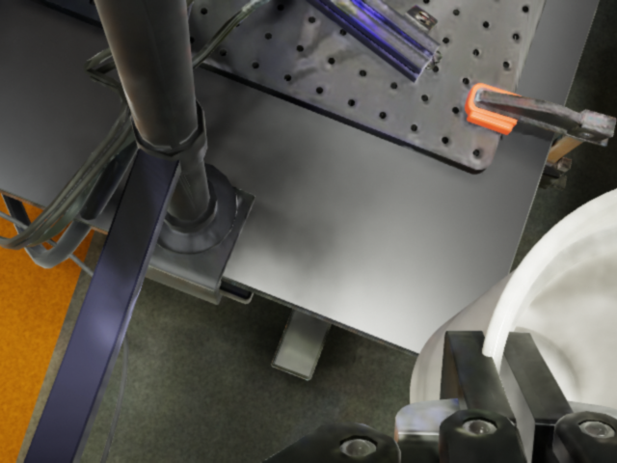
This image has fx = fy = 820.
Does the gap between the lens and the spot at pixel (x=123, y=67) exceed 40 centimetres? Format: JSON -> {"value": false}
